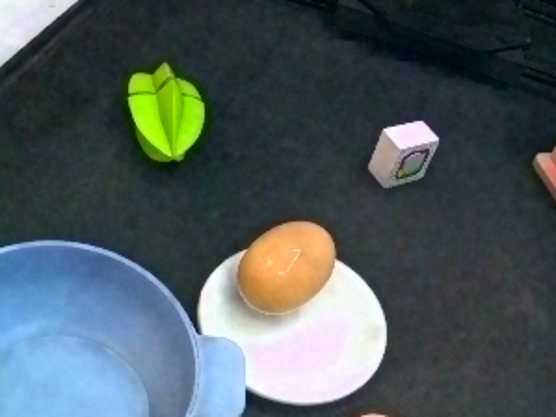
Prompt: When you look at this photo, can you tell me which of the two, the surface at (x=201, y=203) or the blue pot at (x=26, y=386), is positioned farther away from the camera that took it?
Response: the surface at (x=201, y=203)

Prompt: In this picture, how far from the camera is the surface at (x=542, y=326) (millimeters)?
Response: 358 millimeters

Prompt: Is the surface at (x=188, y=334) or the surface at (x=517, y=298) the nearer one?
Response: the surface at (x=188, y=334)

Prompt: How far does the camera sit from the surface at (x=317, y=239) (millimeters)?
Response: 314 millimeters

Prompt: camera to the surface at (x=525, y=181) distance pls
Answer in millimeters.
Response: 457 millimeters

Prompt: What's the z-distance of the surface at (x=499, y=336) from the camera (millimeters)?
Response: 347 millimeters

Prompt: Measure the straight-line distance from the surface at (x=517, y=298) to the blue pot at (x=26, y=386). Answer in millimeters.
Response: 288 millimeters

